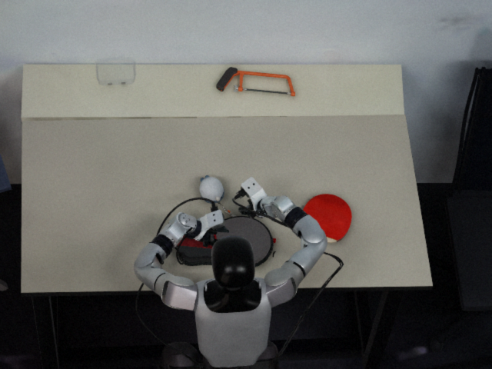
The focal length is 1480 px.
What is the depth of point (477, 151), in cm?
479.3
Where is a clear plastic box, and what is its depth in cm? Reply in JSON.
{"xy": [121, 71], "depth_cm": 466.8}
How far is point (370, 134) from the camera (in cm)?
464.5
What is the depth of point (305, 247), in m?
4.104
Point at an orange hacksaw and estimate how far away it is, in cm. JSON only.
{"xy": [227, 78], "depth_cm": 469.9}
